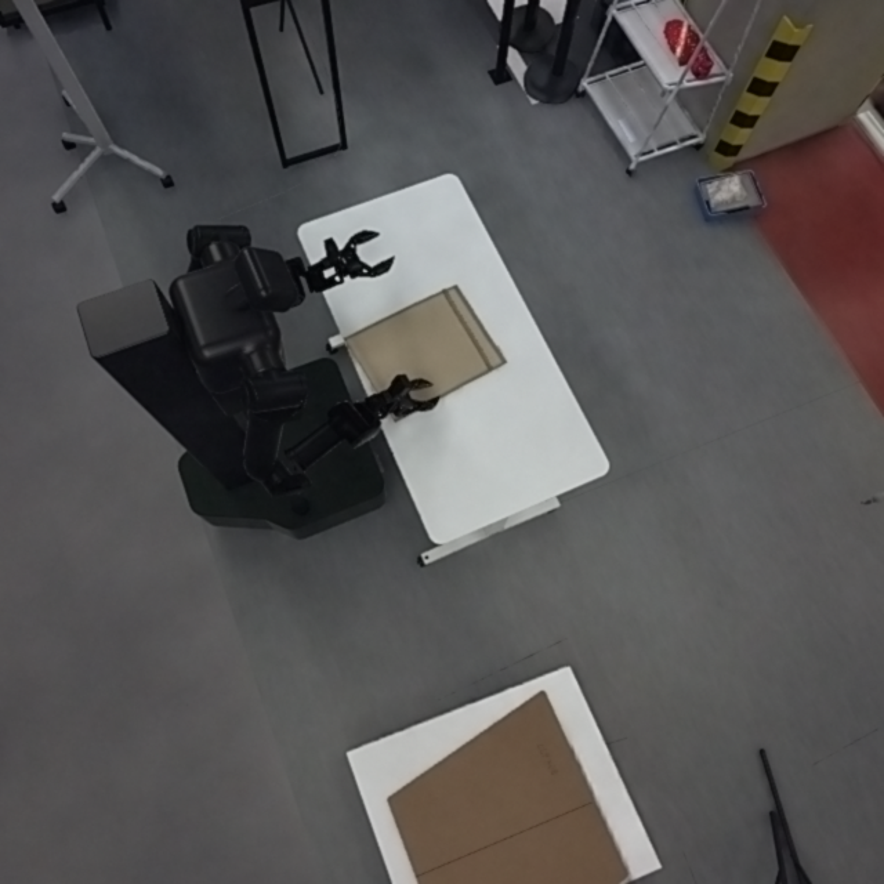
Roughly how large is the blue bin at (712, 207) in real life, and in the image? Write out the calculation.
True size ≈ 30.8 cm
Edges: (697, 200), (760, 190)
Apparent size = √((760 − 697)² + (200 − 190)²) = 64 px
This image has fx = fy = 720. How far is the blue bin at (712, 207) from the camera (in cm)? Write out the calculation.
Distance = focal length × true size ÷ apparent size = 720 × 30.8 ÷ 64 = 346.5 cm
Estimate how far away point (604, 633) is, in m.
2.818
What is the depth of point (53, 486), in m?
2.941
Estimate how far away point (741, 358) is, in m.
3.227
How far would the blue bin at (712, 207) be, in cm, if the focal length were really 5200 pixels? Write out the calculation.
Distance = focal length × true size ÷ apparent size = 5200 × 30.8 ÷ 64 = 2502.5 cm
